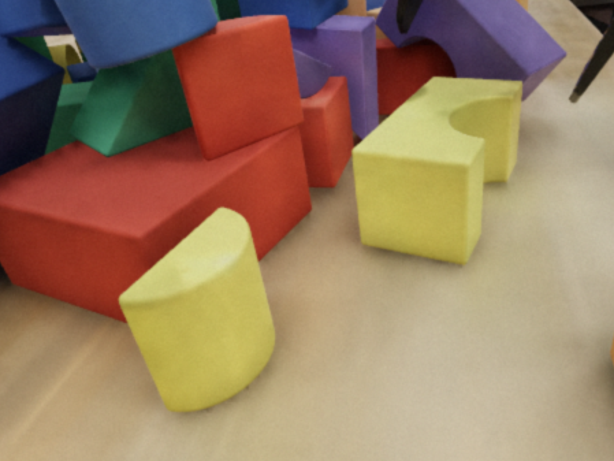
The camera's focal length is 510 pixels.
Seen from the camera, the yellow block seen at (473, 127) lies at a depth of 0.181 metres.
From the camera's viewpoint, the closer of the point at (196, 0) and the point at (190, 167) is the point at (196, 0).
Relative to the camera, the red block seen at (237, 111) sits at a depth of 0.159 metres.
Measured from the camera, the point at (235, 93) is 0.157 metres away.
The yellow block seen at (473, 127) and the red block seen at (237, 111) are 0.085 metres apart.
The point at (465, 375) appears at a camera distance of 0.120 metres.
